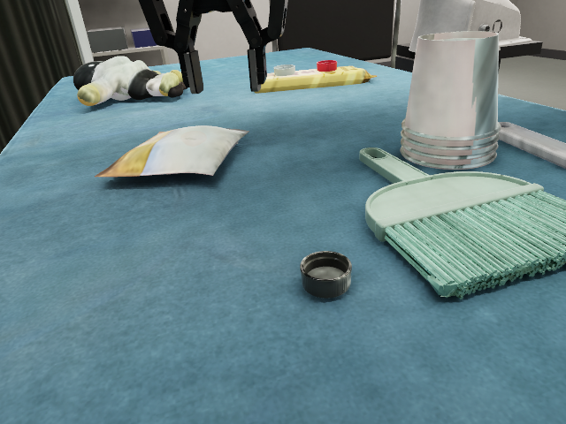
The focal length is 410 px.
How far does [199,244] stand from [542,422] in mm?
191

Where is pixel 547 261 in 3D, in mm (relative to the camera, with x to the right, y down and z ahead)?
(132, 24, 206)

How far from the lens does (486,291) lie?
0.665ft

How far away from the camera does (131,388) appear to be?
0.167 meters

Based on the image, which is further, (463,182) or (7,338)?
(463,182)

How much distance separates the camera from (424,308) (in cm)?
19.5

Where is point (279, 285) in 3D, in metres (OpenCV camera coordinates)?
(-0.002, 0.039, 0.218)

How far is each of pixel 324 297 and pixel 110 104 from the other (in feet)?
1.829

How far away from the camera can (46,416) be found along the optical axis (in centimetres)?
15.8

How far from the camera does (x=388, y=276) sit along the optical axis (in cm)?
21.9

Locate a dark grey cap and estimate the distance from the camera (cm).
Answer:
(319, 276), 21.7 cm

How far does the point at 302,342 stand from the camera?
0.182 metres

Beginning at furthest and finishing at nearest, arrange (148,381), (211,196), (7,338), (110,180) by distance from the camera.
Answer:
(110,180) → (211,196) → (7,338) → (148,381)

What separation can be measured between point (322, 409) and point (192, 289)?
98 mm

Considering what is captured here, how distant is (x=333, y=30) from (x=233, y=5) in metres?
1.295

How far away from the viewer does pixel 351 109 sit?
0.513 metres

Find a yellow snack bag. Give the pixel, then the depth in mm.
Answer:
(302, 79), 631 mm

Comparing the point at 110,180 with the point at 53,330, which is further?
the point at 110,180

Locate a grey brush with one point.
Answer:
(554, 151)

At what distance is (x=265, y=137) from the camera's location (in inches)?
17.35
